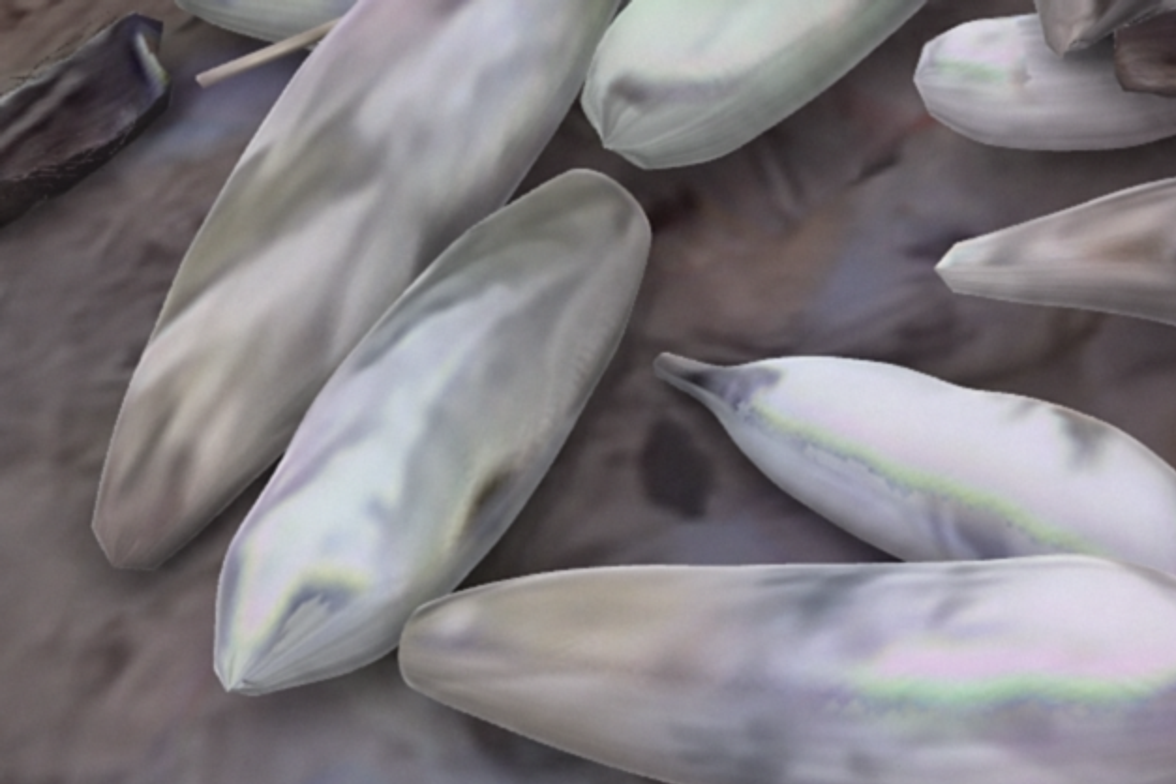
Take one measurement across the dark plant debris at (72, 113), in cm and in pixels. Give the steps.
Actual size ~ 3.4 cm
Edges: (44, 71), (106, 163)
Size in the image = sqrt((106 - 44)**2 + (163 - 71)**2) = 111 px
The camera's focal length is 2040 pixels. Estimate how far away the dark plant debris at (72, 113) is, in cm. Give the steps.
Distance from the camera = focal length * actual size / size in the image = 2040 * 3.4 / 111 = 62.5 cm
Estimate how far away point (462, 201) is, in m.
0.552
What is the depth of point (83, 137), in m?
0.619
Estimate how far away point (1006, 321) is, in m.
0.536
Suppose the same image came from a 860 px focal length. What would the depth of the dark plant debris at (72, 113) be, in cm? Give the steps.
Distance from the camera = focal length * actual size / size in the image = 860 * 3.4 / 111 = 26.3 cm
